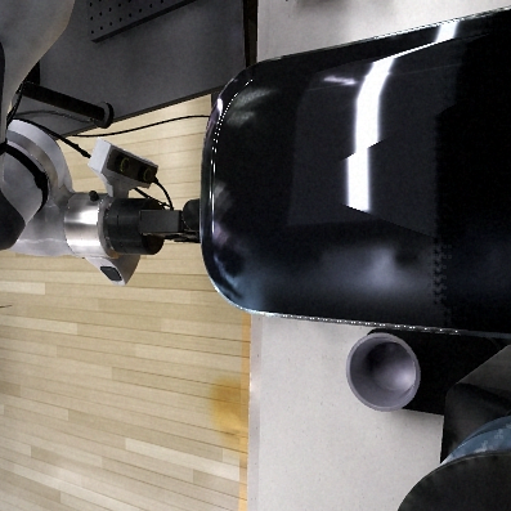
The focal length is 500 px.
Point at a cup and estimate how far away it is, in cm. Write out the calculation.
Pixel: (388, 379)
Opposite edges: (383, 333), (383, 411)
Apparent size = 411 − 333 = 78 px
Real size ≈ 8.4 cm
Depth = focal length × real size ÷ apparent size = 500 × 8.4 ÷ 78 = 53.8 cm
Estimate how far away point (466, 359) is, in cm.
53.4
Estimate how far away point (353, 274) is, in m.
0.288
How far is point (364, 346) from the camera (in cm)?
55.9
